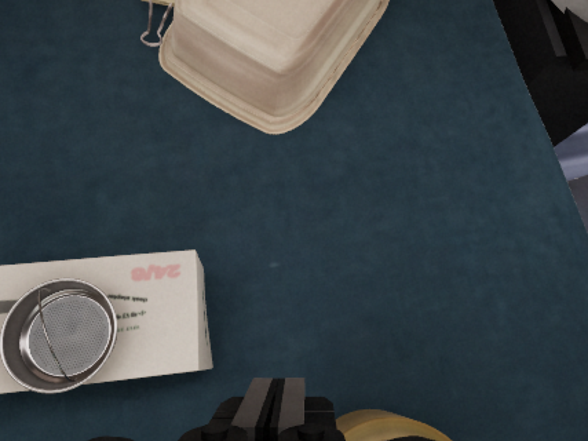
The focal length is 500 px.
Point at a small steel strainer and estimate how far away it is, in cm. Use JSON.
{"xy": [39, 324], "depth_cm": 24.4}
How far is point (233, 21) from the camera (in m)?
0.33
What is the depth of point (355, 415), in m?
0.29
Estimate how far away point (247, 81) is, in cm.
34.5
